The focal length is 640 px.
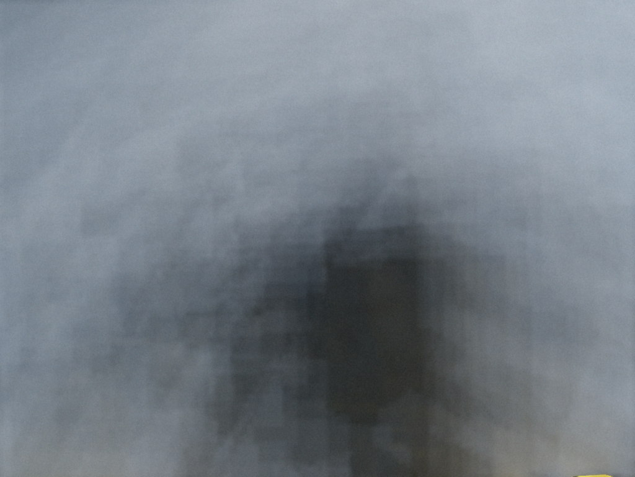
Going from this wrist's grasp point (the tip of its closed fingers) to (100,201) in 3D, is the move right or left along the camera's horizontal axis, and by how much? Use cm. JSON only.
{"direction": "left", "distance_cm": 2.6}

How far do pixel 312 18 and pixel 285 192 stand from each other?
21 millimetres

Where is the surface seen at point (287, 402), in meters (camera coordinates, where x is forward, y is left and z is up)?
(0.078, 0.004, -0.020)

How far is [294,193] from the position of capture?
7.7cm

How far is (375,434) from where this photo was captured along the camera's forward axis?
7.8cm

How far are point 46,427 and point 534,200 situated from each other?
0.065 metres

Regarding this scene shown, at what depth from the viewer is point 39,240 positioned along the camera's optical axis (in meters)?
0.077

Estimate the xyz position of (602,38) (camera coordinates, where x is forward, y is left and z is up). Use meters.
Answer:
(0.076, -0.034, 0.024)

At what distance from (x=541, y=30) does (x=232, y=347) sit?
2.09 inches

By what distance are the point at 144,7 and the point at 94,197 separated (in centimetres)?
2.3

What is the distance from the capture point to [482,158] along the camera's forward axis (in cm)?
7.6

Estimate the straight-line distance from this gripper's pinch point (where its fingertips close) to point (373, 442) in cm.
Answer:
2.0

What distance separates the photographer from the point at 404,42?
0.076 meters

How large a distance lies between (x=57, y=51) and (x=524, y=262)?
61mm

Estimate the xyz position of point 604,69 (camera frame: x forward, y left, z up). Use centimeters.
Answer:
(7.6, -3.4, 2.0)

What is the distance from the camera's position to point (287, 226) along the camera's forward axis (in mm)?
77

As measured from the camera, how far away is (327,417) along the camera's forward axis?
78 mm

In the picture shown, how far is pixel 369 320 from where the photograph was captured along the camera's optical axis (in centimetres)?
7.7

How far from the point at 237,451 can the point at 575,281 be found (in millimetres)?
46

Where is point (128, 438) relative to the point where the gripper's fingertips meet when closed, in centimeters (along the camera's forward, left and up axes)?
(-1.5, 2.3, 1.2)

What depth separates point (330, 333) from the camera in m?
0.077
